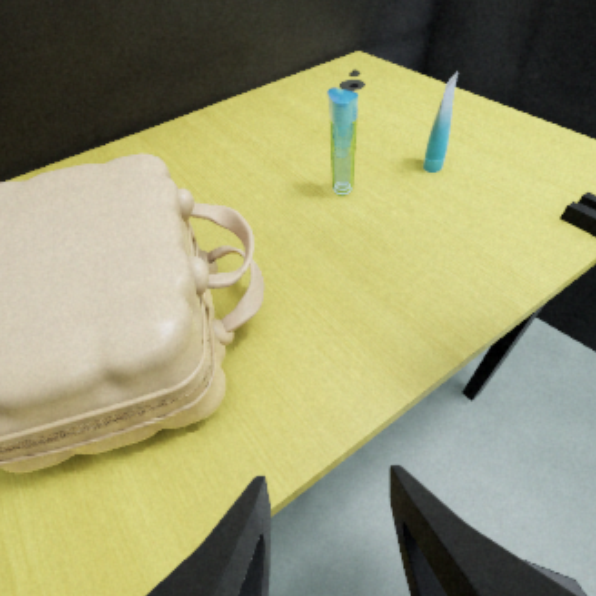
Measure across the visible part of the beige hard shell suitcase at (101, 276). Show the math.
Physical size: about 34.3 cm
Opposite edges: (19, 472), (152, 155)
Size in pixels = sqrt((152 - 19)^2 + (472 - 155)^2) = 344 px
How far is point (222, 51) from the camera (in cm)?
72.2
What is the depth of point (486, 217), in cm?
52.7
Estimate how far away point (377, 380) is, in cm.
38.9
